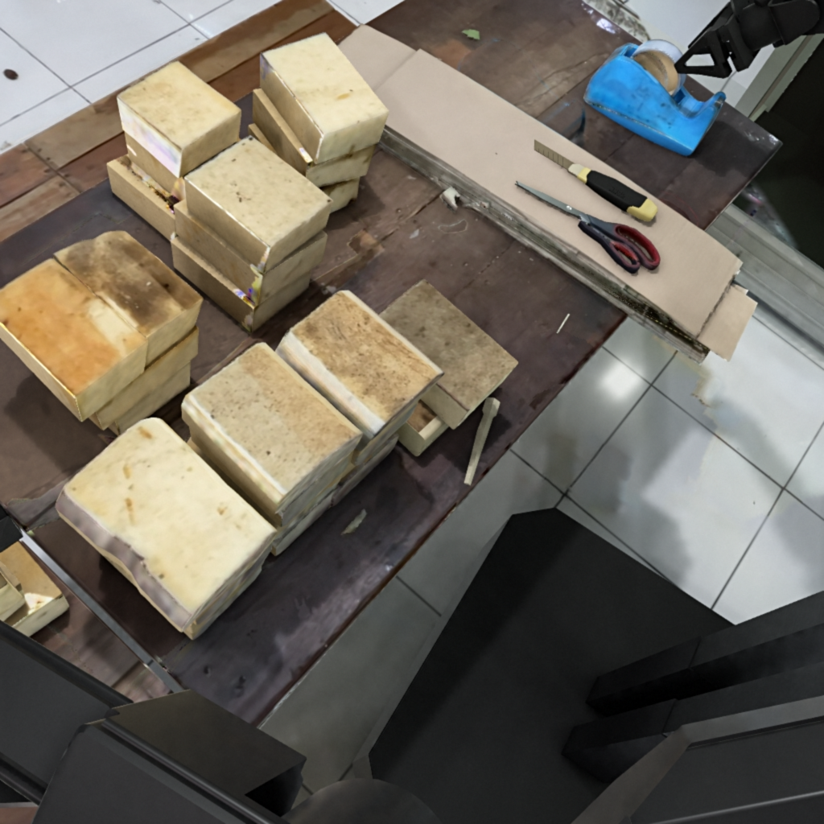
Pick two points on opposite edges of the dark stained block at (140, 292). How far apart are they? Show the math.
Physical size ≈ 12.8 cm
Endpoints: (94, 238), (179, 338)
Size in the image = √((179 - 94)² + (338 - 238)²) = 131 px
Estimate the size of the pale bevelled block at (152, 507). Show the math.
Physical size ≈ 15.1 cm
Endpoints: (98, 455), (232, 584)
Size in the image = √((232 - 98)² + (584 - 455)²) = 186 px
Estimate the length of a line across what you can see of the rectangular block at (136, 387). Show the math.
Physical size ≈ 13.4 cm
Endpoints: (94, 423), (197, 338)
Size in the image = √((197 - 94)² + (423 - 338)²) = 134 px
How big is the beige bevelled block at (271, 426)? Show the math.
Physical size ≈ 12.8 cm
Endpoints: (216, 371), (321, 476)
Size in the image = √((321 - 216)² + (476 - 371)²) = 148 px
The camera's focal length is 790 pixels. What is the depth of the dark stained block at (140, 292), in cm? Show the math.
Distance from the camera = focal length · physical size / size in the image = 790 · 12.8 / 131 = 77.2 cm
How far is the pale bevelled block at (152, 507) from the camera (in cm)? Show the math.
Distance from the camera = focal length · physical size / size in the image = 790 · 15.1 / 186 = 64.1 cm
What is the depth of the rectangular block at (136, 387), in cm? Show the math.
Distance from the camera = focal length · physical size / size in the image = 790 · 13.4 / 134 = 79.0 cm
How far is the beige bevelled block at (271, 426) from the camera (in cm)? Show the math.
Distance from the camera = focal length · physical size / size in the image = 790 · 12.8 / 148 = 68.3 cm
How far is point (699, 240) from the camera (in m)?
1.100
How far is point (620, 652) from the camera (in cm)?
137.4
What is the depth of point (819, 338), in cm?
202.1
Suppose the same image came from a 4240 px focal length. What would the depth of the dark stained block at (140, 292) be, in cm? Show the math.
Distance from the camera = focal length · physical size / size in the image = 4240 · 12.8 / 131 = 414.3 cm
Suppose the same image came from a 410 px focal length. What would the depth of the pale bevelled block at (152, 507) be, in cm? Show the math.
Distance from the camera = focal length · physical size / size in the image = 410 · 15.1 / 186 = 33.3 cm
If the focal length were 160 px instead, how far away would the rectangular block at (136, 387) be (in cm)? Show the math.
Distance from the camera = focal length · physical size / size in the image = 160 · 13.4 / 134 = 16.0 cm
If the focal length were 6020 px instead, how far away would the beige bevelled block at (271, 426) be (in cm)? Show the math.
Distance from the camera = focal length · physical size / size in the image = 6020 · 12.8 / 148 = 520.6 cm
